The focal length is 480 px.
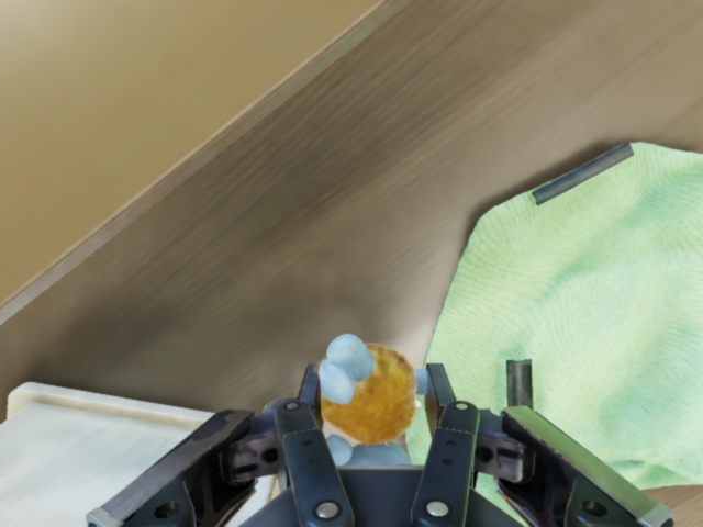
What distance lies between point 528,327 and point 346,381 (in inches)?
4.75

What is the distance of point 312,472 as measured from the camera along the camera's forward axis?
123mm

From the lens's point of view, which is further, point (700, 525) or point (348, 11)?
point (700, 525)

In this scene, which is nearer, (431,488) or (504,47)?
(431,488)

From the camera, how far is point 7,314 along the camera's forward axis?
0.13 m

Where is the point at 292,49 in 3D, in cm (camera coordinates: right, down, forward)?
(-1.3, -4.7, 10.6)

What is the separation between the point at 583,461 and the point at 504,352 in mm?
121

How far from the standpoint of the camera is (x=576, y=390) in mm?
248

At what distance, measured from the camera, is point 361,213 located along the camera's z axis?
0.24m

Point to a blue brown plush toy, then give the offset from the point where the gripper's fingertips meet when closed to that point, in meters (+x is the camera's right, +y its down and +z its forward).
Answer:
(377, 406), offset (-0.001, 0.001, -0.030)

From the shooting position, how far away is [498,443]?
0.508ft

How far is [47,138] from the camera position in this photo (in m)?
0.11

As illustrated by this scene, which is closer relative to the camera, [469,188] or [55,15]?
[55,15]

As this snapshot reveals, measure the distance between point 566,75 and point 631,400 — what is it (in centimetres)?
16.5

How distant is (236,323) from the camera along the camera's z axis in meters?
0.26

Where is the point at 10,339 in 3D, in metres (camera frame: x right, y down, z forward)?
(-0.180, 0.040, 0.259)

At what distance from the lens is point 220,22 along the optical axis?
0.11m

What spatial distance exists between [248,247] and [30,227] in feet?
0.43
